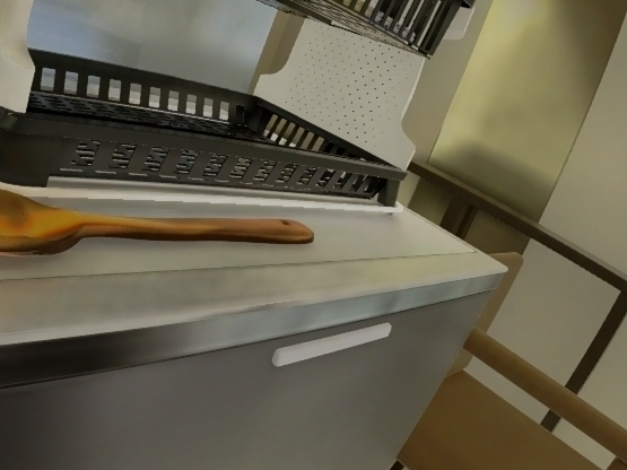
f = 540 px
sensor-to-dark side table at [473, 199] distance (cm): 140.2
sensor-to-surface at [81, 251] distance (cm): 28.0
sensor-to-surface at [294, 421] distance (cm): 42.3
sensor-to-surface at [250, 290] distance (cm): 31.5
sensor-to-surface at [224, 142] distance (cm): 40.7
sensor-to-surface at [153, 198] distance (cm): 36.0
camera-to-surface at [332, 132] distance (cm): 69.7
